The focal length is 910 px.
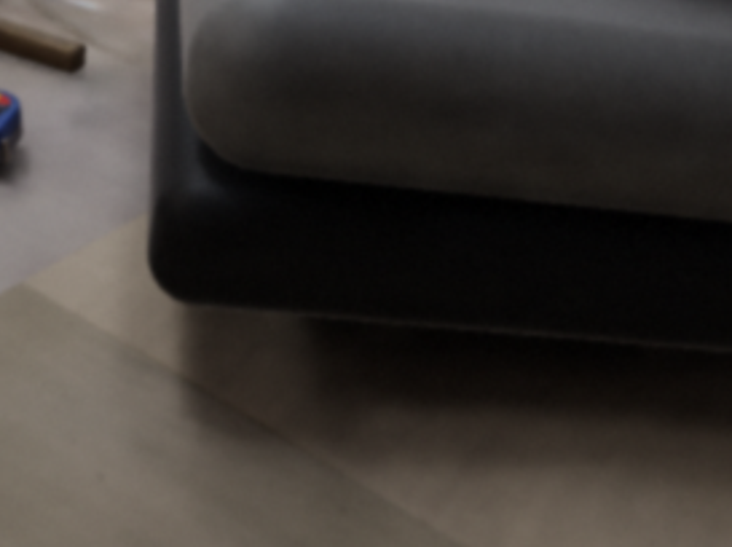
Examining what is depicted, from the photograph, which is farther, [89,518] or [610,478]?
[610,478]

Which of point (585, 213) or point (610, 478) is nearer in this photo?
point (585, 213)

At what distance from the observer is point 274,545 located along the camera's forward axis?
389mm

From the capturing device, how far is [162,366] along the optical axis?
460mm

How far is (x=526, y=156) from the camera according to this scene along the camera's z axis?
0.40 metres

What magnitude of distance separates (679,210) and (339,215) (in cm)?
16.5

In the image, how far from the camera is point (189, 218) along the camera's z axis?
38.7 centimetres

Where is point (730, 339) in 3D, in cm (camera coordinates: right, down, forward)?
(17.6, 3.0, 48.1)

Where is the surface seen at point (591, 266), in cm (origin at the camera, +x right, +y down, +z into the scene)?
(10.2, -0.5, 43.9)

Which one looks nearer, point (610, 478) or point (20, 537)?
point (20, 537)

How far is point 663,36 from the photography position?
0.42 m

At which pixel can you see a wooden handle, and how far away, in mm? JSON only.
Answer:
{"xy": [68, 60], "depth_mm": 708}

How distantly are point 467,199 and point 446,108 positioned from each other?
0.06m

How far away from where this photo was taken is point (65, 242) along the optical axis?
1.725ft

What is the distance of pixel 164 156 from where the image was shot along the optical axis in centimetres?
42.1

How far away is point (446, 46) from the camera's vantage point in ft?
1.24

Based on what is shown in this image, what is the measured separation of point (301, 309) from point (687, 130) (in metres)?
0.19

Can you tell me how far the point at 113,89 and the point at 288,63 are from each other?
0.40 meters
